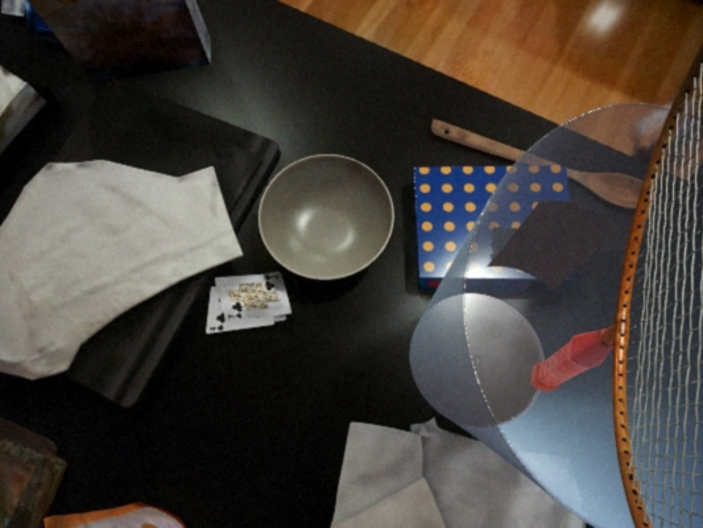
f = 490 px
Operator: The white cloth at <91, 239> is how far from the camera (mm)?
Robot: 570
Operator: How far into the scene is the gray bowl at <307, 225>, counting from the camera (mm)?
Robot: 649
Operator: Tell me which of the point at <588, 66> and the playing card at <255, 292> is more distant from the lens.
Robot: point at <588, 66>
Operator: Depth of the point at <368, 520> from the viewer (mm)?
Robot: 499
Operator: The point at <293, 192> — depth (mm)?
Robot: 642
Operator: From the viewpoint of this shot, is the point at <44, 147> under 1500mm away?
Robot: yes
